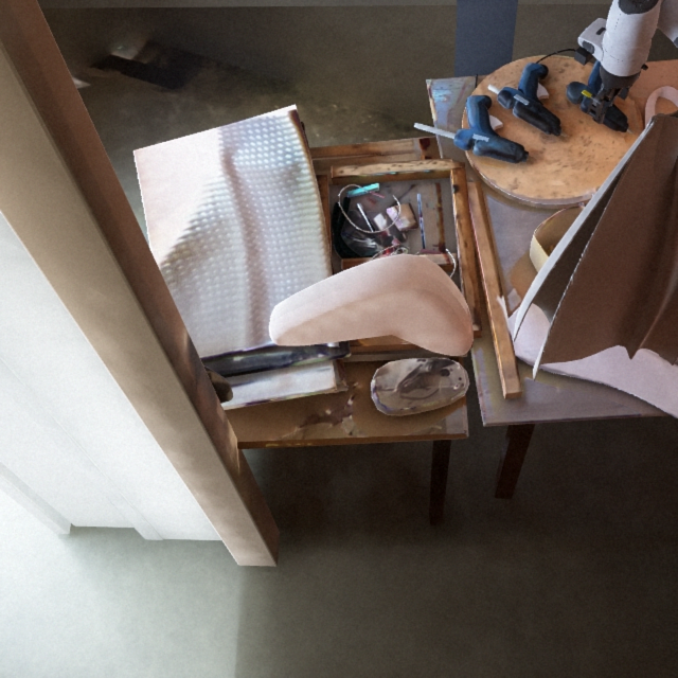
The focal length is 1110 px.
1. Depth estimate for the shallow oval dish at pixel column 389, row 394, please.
206 centimeters.
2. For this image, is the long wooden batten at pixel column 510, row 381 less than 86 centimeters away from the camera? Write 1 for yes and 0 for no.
0
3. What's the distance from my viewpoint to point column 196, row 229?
215 centimeters.
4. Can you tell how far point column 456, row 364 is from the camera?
209 centimeters.
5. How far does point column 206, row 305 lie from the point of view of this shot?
209 centimeters.
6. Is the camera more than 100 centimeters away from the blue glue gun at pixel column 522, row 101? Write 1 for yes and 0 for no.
1
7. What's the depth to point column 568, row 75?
232 centimeters.
